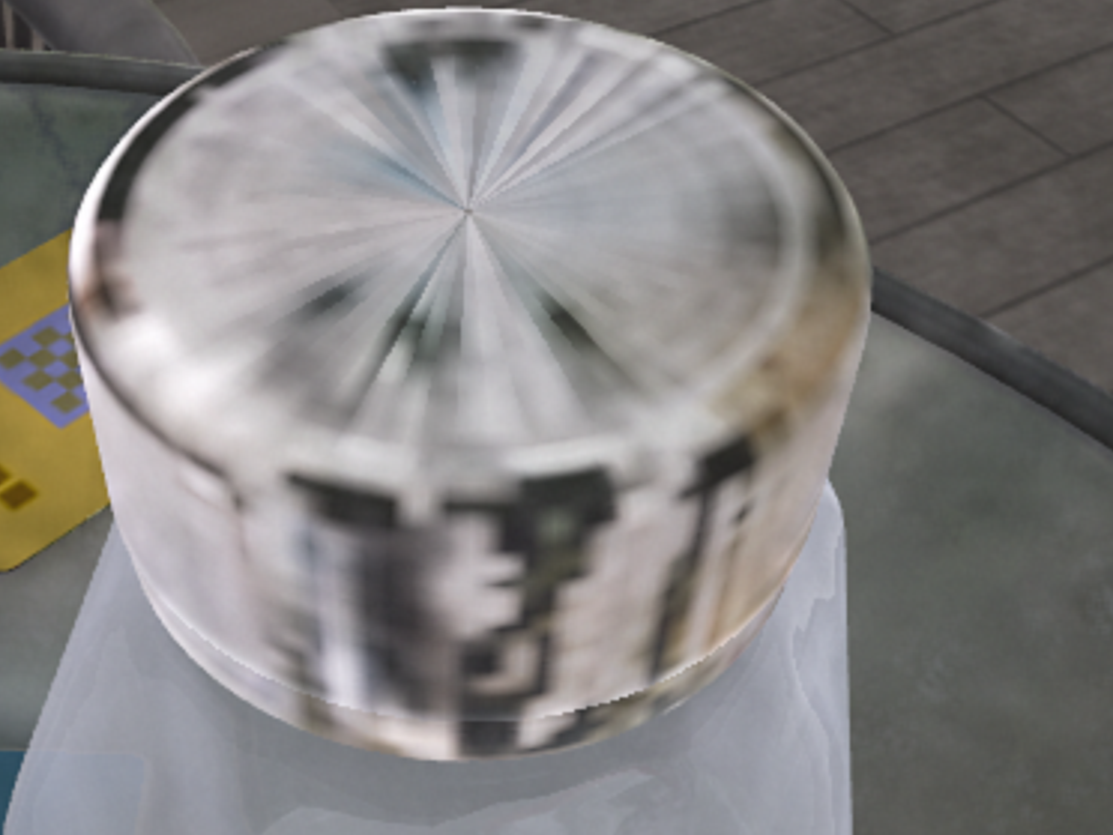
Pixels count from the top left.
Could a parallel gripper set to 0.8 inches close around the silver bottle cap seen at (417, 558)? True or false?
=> False.
